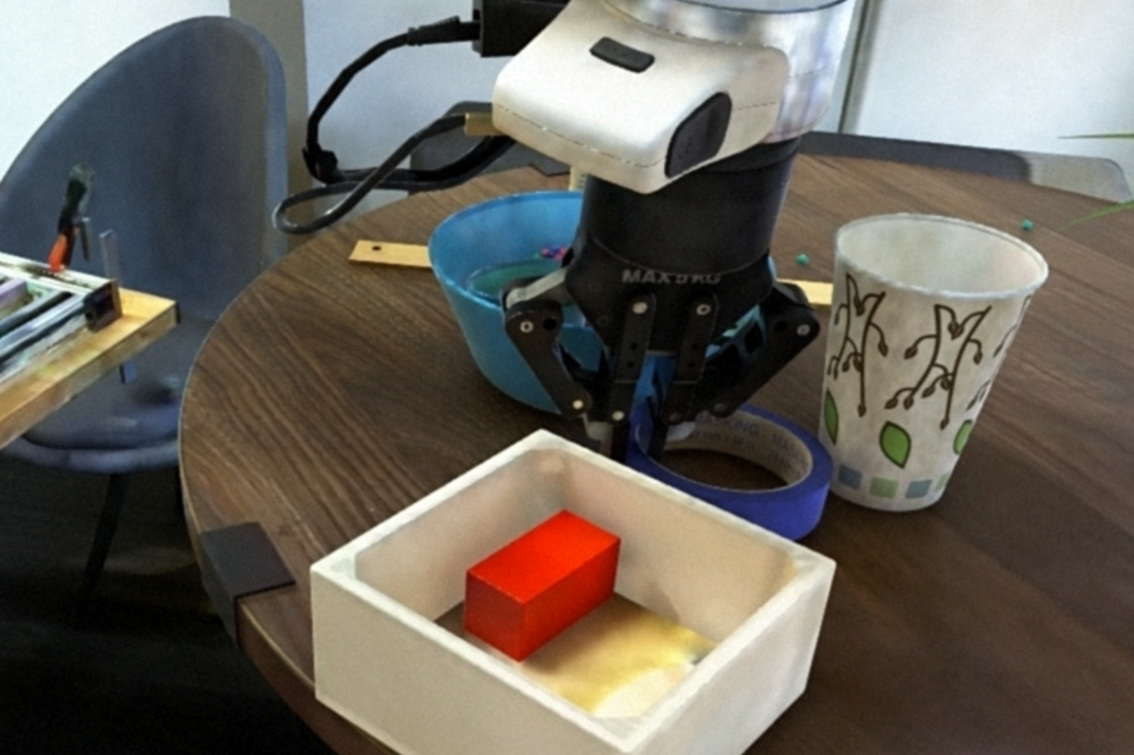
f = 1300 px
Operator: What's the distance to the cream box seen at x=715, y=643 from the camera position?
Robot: 503 millimetres
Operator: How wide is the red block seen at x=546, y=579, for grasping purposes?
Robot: 40 millimetres
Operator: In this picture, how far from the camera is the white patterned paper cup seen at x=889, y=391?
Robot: 557 millimetres
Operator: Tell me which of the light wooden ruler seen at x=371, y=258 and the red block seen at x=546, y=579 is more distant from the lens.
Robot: the light wooden ruler
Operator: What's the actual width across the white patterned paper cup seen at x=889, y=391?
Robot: 72 millimetres
